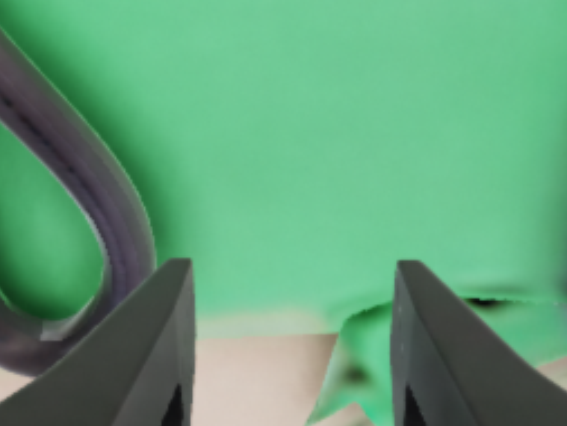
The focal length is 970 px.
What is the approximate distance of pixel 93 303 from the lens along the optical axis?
0.592 ft

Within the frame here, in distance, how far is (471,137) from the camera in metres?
0.166

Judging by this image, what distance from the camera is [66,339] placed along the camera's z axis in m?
0.183

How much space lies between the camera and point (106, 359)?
8.4 cm

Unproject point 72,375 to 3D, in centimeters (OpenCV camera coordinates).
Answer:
(-1.7, 1.3, 8.1)

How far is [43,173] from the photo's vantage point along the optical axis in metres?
0.172

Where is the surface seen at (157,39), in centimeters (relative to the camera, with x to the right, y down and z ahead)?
(-2.0, -2.8, 15.6)

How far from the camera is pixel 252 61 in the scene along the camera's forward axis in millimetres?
158

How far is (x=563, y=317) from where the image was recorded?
18.7 centimetres

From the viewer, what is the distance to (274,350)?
0.669 ft

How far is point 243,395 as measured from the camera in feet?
0.694

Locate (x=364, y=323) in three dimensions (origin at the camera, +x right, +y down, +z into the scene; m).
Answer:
(0.016, 0.021, 0.190)
